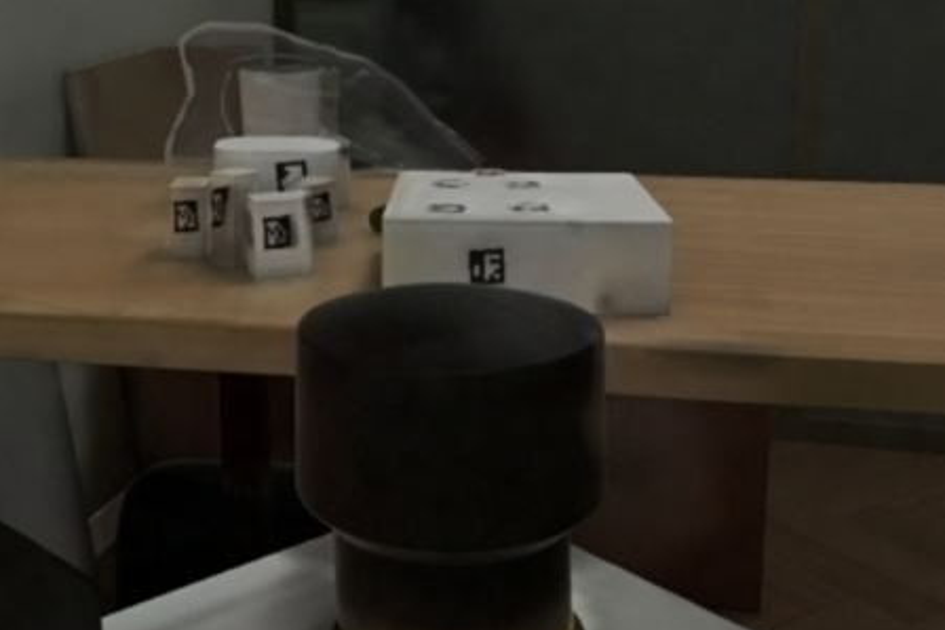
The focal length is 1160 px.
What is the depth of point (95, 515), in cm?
176.4
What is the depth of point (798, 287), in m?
0.718
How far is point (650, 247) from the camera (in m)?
0.650
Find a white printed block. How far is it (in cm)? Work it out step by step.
Position in the image: (292, 213)
Opposite edges: (278, 191), (282, 275)
Span in pixels = √((282 − 278)² + (275 − 191)²) = 84 px
Real span ≈ 5.3 cm
Distance = focal length × real span ÷ span in pixels = 1160 × 5.3 ÷ 84 = 73.2 cm
